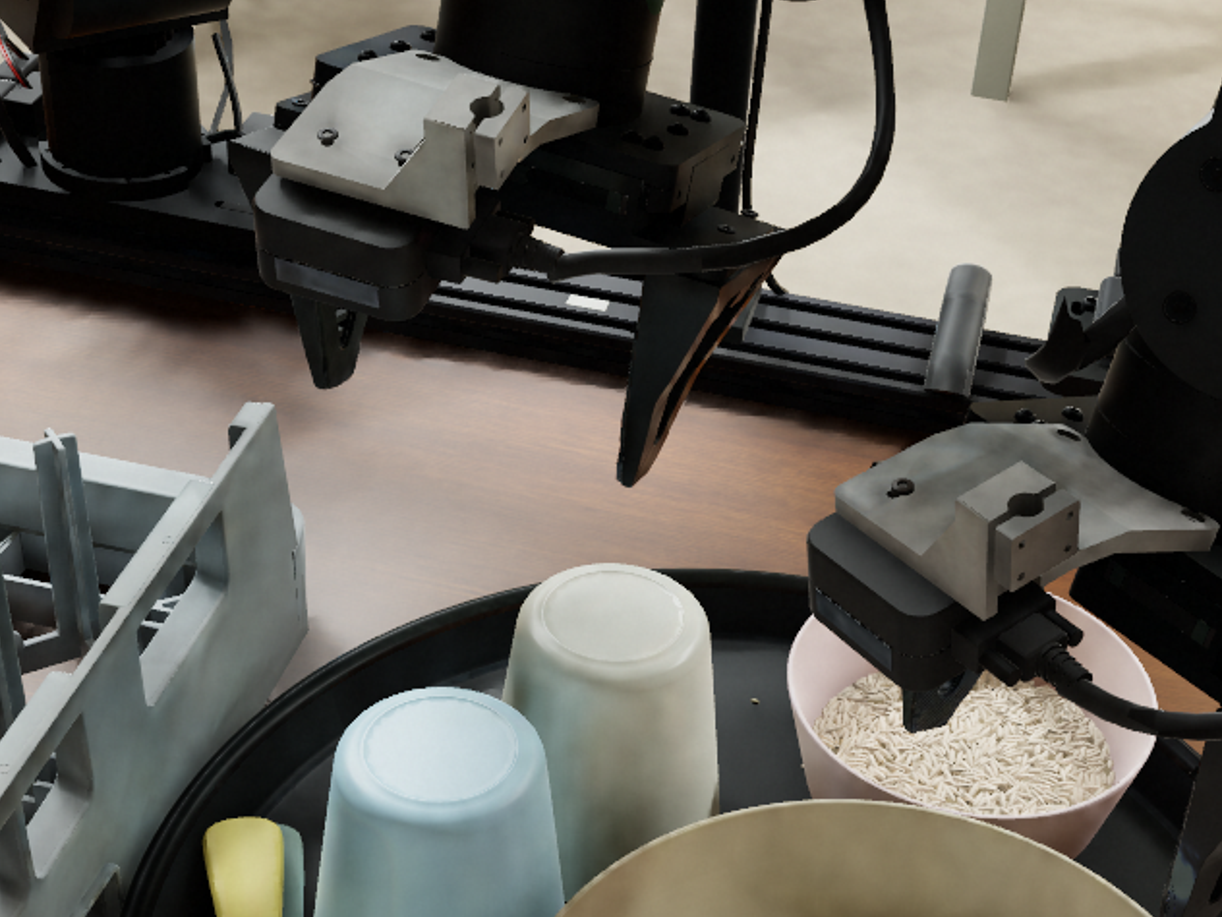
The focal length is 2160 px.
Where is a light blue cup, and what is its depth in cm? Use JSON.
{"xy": [434, 894], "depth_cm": 58.1}
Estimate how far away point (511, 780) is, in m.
0.583
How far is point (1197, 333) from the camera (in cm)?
41.8
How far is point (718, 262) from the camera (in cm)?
51.0
